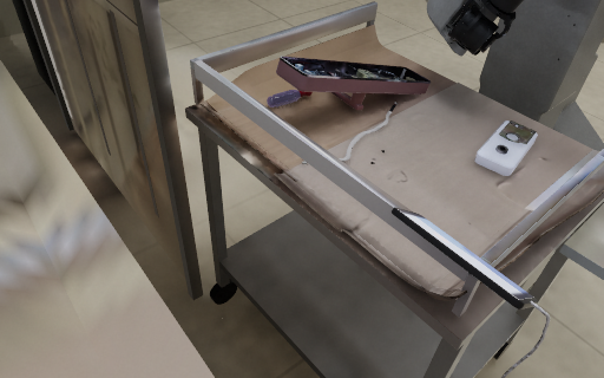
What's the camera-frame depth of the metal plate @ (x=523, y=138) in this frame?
84.1 centimetres

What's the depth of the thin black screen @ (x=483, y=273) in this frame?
46.3 centimetres

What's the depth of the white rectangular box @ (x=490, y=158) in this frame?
80.4 centimetres

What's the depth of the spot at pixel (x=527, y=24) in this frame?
102.7 centimetres

